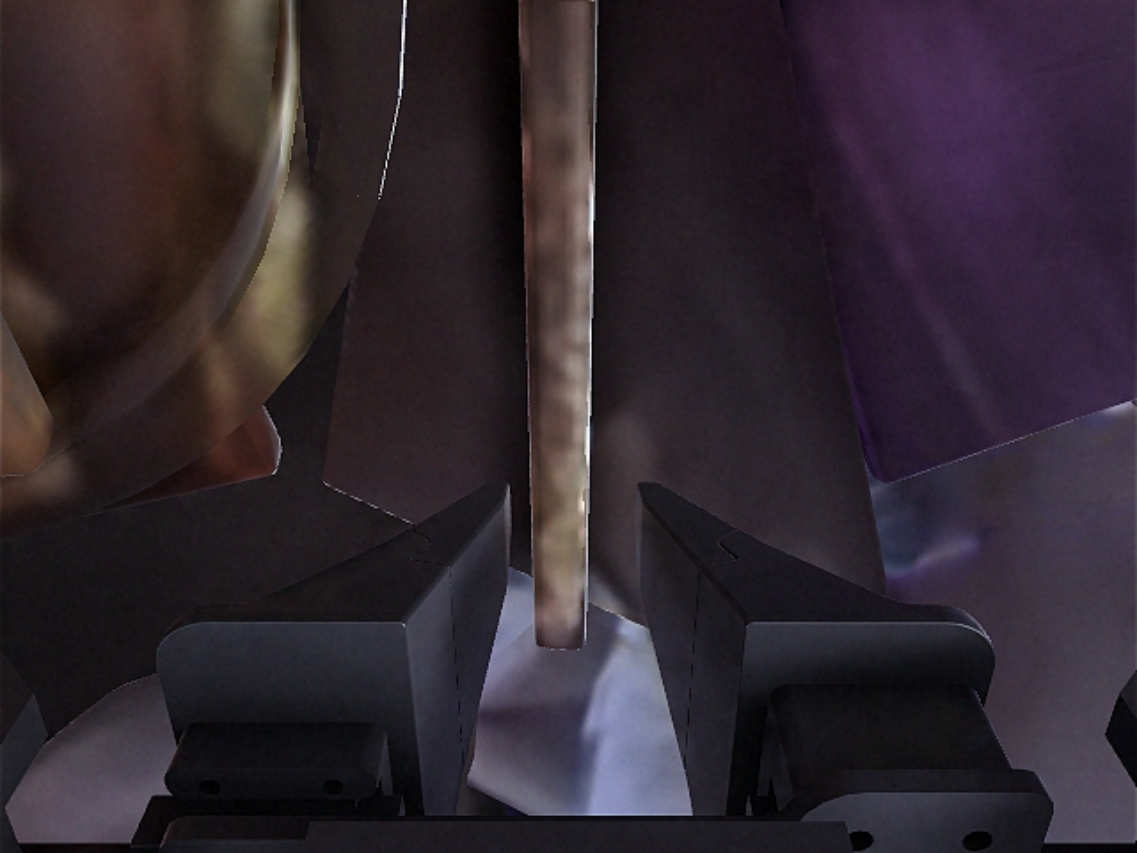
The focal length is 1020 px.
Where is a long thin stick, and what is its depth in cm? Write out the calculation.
Pixel: (560, 468)
Edges: (526, 325), (591, 325)
Size in pixels = 591 - 526 = 65 px
Physical size ≈ 1.4 cm
Distance = focal length * physical size / size in pixels = 1020 * 1.4 / 65 = 22.0 cm
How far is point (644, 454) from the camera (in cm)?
24.7
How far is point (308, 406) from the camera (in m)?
0.507
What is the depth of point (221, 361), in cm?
15.2
